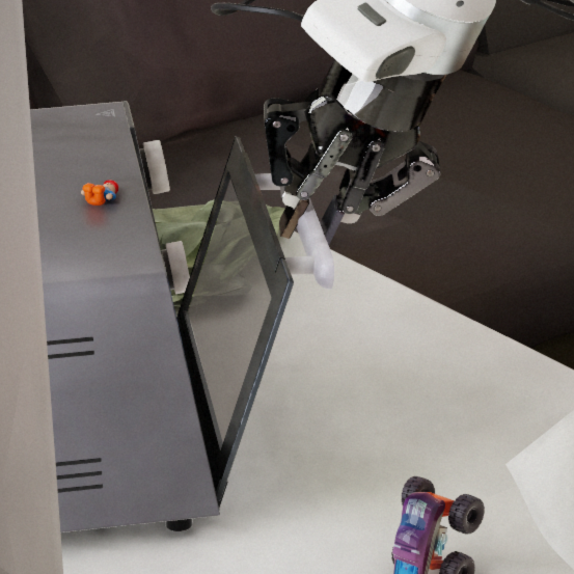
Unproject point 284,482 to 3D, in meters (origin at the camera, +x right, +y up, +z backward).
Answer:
(-0.001, -0.140, -1.786)

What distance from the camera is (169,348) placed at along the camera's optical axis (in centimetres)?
164.2

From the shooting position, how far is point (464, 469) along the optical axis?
1.80 metres

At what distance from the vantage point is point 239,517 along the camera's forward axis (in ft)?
5.71

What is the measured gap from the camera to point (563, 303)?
301.3cm

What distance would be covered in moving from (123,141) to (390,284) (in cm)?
33.7

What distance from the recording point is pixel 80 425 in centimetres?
165.6

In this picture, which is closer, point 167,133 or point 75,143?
point 75,143

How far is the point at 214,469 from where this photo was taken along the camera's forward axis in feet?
5.63

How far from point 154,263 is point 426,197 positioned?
1.51 metres

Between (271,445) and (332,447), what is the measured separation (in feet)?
0.15

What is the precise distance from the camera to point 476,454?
1.82 metres

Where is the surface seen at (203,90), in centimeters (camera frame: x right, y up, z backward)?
(-11.3, 26.6, -336.2)

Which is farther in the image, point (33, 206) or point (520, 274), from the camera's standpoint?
point (520, 274)

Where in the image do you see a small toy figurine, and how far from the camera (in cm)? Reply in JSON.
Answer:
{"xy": [93, 192], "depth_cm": 173.5}

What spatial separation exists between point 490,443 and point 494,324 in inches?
44.66

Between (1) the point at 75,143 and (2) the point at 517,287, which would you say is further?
(2) the point at 517,287

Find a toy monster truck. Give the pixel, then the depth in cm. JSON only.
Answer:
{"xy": [409, 546], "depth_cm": 161.8}

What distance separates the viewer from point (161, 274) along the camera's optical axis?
1.63m
